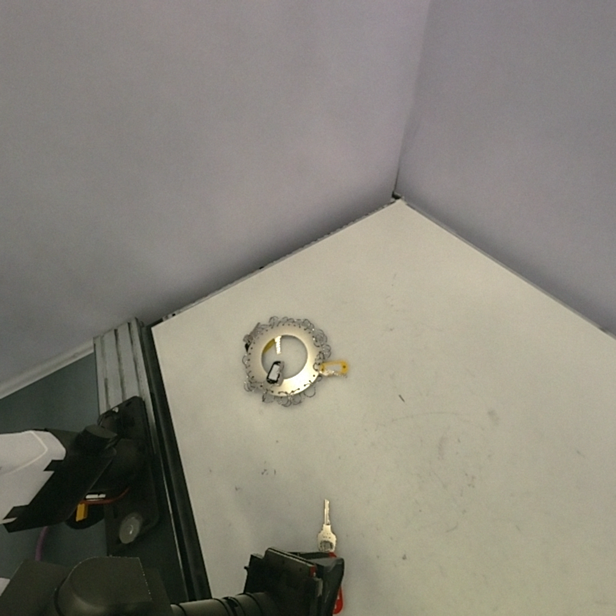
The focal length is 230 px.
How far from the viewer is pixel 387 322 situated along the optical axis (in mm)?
458

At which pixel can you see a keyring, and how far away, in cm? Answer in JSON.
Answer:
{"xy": [270, 380], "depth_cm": 40.2}

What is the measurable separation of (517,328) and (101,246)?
749 millimetres

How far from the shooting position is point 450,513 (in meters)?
0.301

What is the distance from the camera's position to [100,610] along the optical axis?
4.12 inches

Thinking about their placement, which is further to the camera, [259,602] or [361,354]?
[361,354]

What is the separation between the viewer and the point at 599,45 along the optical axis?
0.937ft

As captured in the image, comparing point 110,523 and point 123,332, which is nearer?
point 110,523

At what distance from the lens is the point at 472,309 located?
1.484ft

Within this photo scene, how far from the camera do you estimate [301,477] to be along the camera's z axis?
13.35 inches

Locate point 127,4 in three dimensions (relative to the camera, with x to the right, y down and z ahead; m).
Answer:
(-0.199, -0.335, 0.259)

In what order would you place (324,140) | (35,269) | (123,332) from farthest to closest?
(123,332), (324,140), (35,269)

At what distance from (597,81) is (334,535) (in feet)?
2.193

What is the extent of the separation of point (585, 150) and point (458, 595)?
1.963ft

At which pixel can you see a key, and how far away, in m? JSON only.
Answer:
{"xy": [327, 536], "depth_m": 0.299}

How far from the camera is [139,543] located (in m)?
0.317

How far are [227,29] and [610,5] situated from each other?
0.453 m

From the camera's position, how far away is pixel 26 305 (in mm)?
409

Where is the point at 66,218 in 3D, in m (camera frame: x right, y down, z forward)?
(-0.367, -0.136, 0.358)
